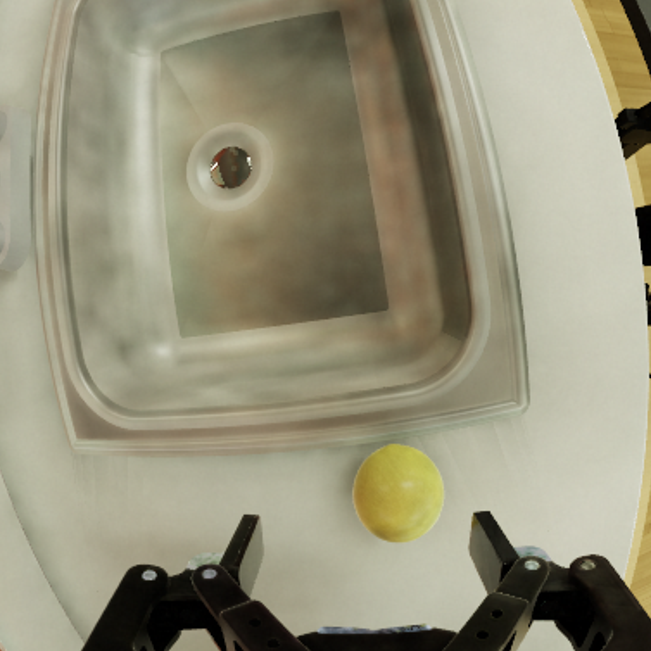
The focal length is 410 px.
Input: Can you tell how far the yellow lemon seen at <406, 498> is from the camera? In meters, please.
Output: About 0.216 meters.
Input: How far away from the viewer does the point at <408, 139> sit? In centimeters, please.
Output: About 32.5 centimeters.
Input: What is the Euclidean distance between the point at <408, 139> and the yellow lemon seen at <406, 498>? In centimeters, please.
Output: About 28.6 centimeters.
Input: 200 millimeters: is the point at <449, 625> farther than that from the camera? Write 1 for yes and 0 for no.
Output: 1
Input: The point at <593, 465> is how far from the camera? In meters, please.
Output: About 0.260 meters.
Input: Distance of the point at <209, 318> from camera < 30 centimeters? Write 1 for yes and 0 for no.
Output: 0
